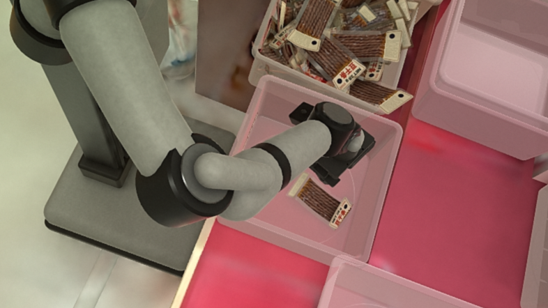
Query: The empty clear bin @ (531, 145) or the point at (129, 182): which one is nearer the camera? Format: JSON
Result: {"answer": "empty clear bin @ (531, 145)"}
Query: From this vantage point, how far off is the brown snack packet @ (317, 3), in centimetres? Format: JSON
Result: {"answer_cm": 109.2}
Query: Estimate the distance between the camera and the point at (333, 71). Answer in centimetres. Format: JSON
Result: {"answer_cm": 107.1}
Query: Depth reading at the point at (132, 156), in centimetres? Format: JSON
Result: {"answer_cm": 51.2}
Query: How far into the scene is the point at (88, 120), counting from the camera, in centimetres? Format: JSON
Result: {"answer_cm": 119.1}
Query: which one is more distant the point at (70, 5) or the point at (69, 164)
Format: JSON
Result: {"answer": "point at (69, 164)"}
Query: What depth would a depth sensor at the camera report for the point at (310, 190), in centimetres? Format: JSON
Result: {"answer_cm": 108.5}
